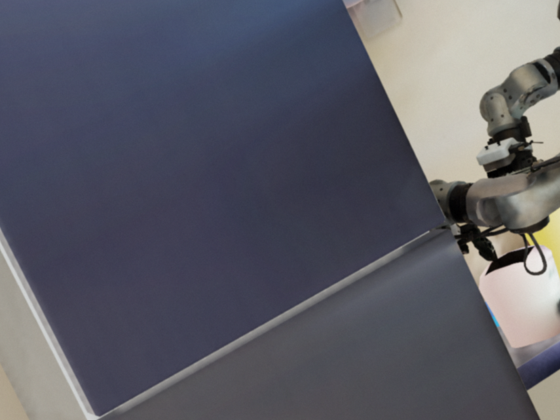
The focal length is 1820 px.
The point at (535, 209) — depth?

2.43 m

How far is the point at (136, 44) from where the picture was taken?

2.21 m

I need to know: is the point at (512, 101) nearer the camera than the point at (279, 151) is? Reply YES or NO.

NO

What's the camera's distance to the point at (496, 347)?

2.37 m

